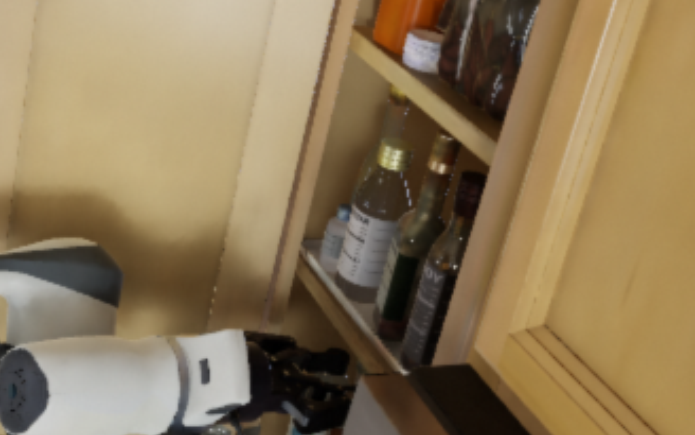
The segment joining the cupboard door at pixel (676, 255) and the shelf at pixel (363, 321) has a length of 465 mm.
The segment joining the spot at (460, 406) and the spot at (649, 18) has a length of 304 mm.
The segment joining the spot at (594, 196) and the spot at (75, 32) has a length of 551 mm.
The segment joining the spot at (170, 259) and the spot at (242, 414) has a length of 208 mm.
The distance from the camera to the spot at (242, 414) comes out to 985 mm.
